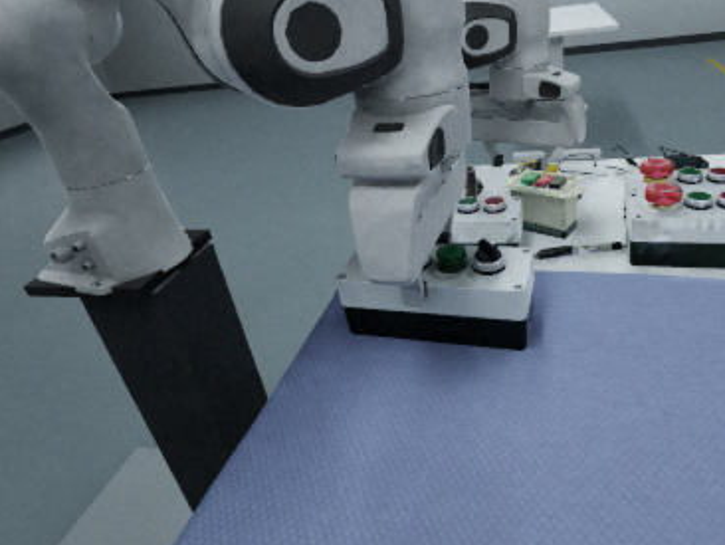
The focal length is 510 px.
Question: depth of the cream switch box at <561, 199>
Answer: 24.6 in

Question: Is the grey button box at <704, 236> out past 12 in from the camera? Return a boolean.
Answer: true

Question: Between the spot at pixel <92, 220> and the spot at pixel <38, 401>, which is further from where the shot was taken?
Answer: the spot at pixel <38, 401>

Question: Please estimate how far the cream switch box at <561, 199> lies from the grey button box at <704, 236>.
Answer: 6.6 in

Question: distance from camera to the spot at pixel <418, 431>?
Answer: 15.1 in

